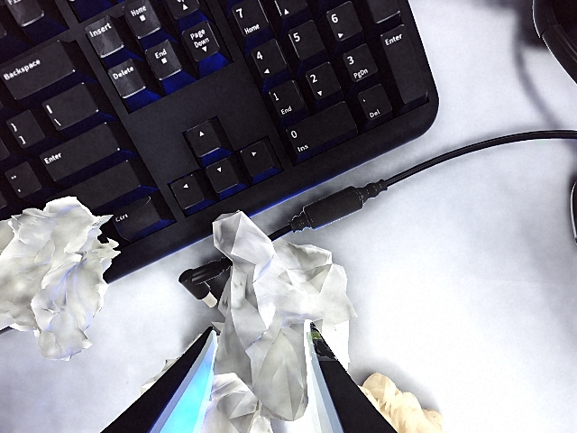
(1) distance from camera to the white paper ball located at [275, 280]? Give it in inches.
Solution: The depth is 3.7 in.
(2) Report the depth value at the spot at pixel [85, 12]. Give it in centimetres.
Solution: About 10.1 cm.
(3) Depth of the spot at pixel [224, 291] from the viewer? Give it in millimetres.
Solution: The spot at pixel [224, 291] sits about 118 mm away.
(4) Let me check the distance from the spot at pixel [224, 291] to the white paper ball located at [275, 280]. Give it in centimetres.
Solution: Best guess: 3.9 cm.
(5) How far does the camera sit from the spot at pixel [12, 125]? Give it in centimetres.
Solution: The camera is 10.3 cm from the spot at pixel [12, 125].
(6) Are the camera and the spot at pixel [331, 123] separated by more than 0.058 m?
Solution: Yes.
